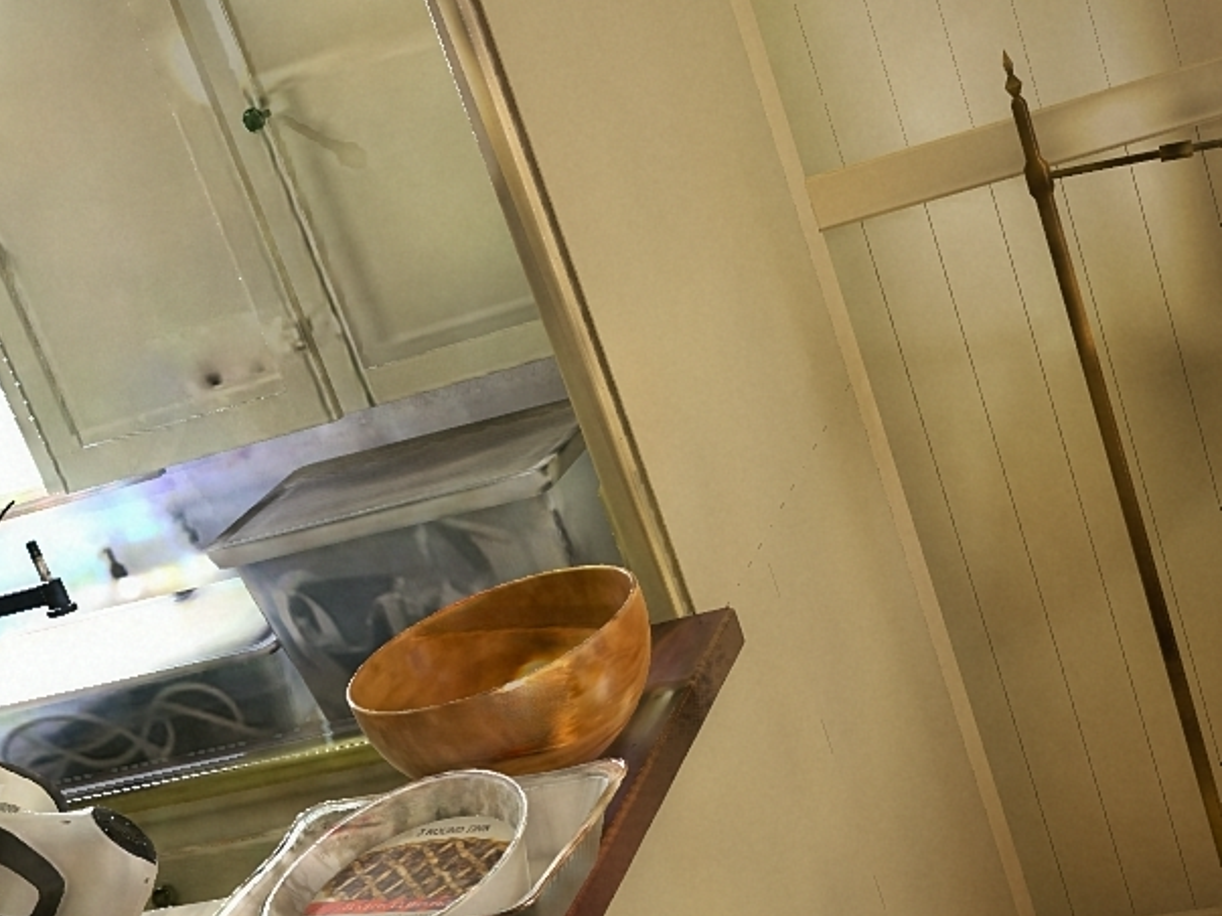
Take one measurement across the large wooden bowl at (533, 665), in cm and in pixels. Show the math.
True size ≈ 25.6 cm
Edge pixels: (354, 716), (650, 648)
Size in pixels = sqrt((650 - 354)^2 + (716 - 648)^2) = 304 px
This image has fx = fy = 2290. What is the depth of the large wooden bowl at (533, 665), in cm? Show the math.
Distance from the camera = focal length * true size / size in pixels = 2290 * 25.6 / 304 = 192.8 cm
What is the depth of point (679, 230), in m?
2.44
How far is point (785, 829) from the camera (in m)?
2.38
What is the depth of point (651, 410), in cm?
226.1
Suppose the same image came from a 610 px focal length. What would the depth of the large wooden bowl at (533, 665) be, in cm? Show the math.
Distance from the camera = focal length * true size / size in pixels = 610 * 25.6 / 304 = 51.4 cm
